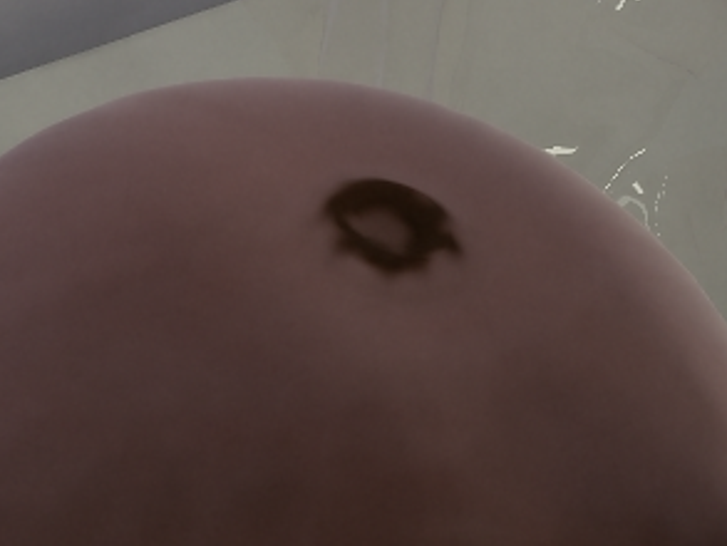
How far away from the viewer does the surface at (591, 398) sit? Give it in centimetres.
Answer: 7.2 centimetres.
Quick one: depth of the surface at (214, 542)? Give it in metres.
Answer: 0.061 metres.
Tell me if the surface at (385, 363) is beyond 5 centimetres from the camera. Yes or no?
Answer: Yes.
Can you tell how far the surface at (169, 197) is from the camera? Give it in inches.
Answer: 3.0 inches.
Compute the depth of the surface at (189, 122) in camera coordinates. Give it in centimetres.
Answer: 8.3 centimetres.
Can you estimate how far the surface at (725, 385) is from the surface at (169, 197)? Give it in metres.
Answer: 0.041 metres.
